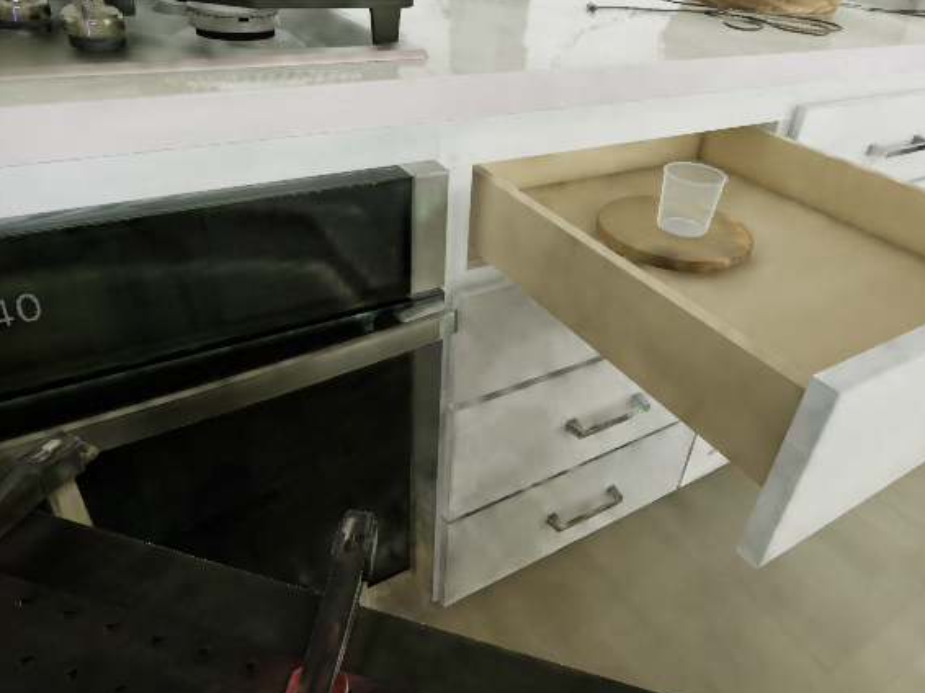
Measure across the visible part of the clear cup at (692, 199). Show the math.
Real size ≈ 6.0 cm
Endpoints: (661, 196), (717, 203)
Size in pixels = √((717 - 661)² + (203 - 196)²) = 56 px
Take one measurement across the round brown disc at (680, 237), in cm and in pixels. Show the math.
Real size ≈ 17.3 cm
Endpoints: (596, 218), (751, 253)
Size in pixels = √((751 - 596)² + (253 - 218)²) = 159 px
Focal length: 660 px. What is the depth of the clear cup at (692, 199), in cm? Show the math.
Depth = focal length × real size / size in pixels = 660 × 6.0 / 56 = 70.7 cm
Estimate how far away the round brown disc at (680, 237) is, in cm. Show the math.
Depth = focal length × real size / size in pixels = 660 × 17.3 / 159 = 71.8 cm
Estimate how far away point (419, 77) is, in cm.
55.9
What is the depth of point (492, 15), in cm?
86.0
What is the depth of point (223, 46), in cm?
55.5
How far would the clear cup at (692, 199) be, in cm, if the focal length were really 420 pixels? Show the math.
Depth = focal length × real size / size in pixels = 420 × 6.0 / 56 = 45.0 cm
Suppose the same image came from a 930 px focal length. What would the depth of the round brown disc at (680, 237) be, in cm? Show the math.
Depth = focal length × real size / size in pixels = 930 × 17.3 / 159 = 101.2 cm
